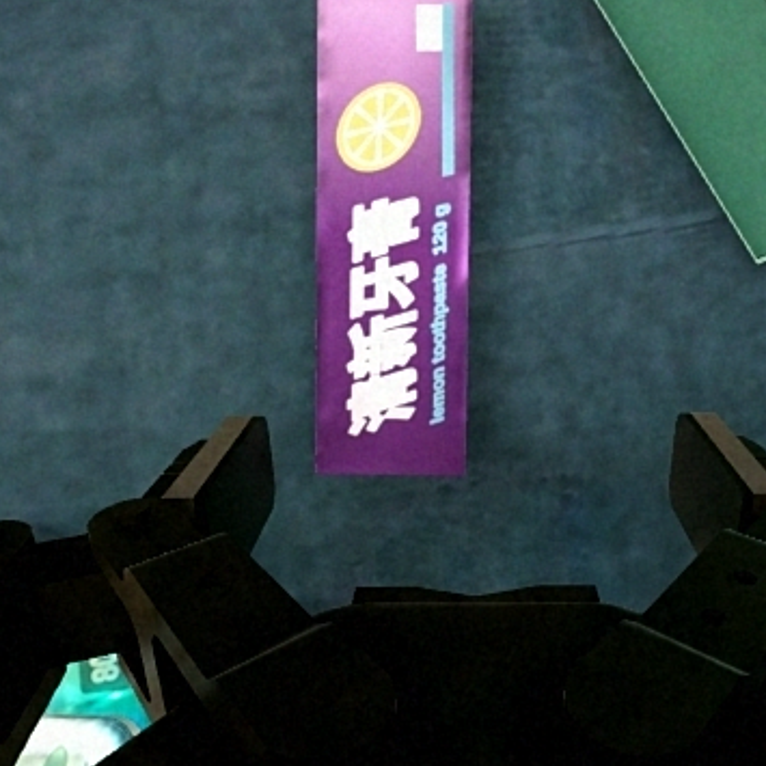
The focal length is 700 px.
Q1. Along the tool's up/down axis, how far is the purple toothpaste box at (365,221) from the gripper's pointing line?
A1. up: 32 millimeters

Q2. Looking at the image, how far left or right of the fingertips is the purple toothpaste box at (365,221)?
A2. left: 38 millimeters

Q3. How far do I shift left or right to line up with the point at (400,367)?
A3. left: 26 millimeters

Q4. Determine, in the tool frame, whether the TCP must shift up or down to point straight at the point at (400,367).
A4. down

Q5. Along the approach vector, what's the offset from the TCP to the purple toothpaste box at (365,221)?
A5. about 125 millimeters

